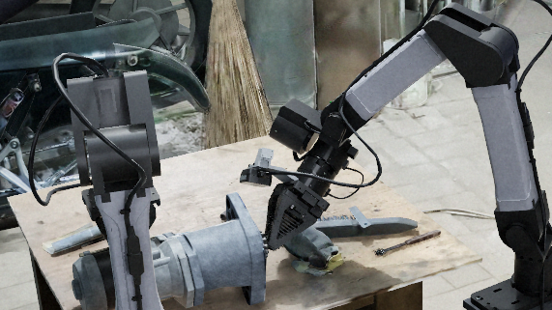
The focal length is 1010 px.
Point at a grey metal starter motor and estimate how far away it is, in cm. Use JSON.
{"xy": [228, 264], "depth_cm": 146.6}
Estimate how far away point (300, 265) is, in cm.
161.9
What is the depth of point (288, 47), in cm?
312.1
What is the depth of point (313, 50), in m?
3.205
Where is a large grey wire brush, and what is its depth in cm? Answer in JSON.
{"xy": [349, 228], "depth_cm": 169.4}
